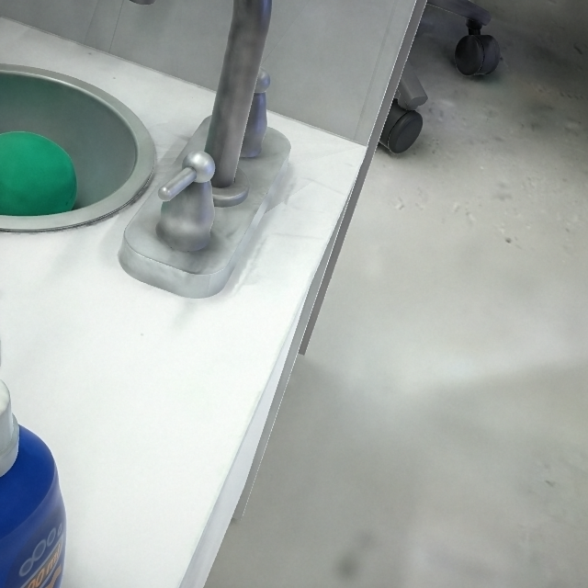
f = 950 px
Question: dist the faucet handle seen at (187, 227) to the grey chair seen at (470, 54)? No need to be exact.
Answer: Roughly 139 cm.

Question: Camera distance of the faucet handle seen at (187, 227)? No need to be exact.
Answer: Roughly 48 cm.

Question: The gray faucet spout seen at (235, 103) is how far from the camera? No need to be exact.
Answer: Roughly 49 cm.

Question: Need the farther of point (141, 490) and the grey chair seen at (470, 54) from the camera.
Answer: The grey chair seen at (470, 54).

